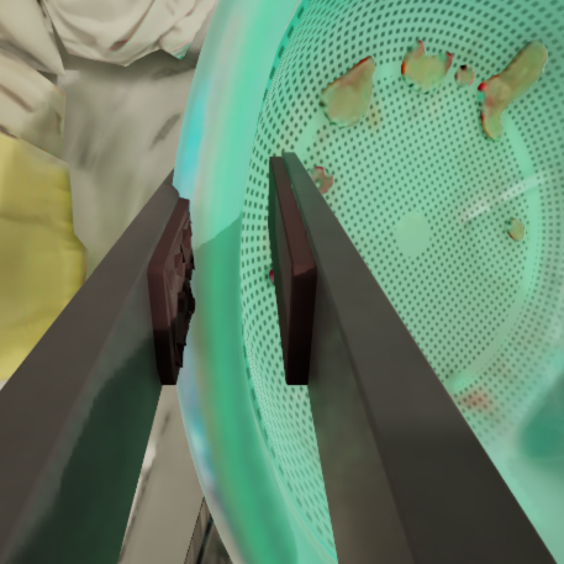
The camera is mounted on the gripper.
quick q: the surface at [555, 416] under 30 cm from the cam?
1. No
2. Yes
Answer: 2. Yes
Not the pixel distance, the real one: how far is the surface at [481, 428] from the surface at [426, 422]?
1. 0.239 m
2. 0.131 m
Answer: 1. 0.239 m
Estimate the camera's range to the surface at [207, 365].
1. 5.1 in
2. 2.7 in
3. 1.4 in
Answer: 2. 2.7 in
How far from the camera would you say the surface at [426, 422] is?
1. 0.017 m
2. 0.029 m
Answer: 2. 0.029 m
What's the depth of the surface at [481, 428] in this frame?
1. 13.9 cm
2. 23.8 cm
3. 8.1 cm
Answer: 2. 23.8 cm
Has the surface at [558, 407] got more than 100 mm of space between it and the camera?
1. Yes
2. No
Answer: 1. Yes
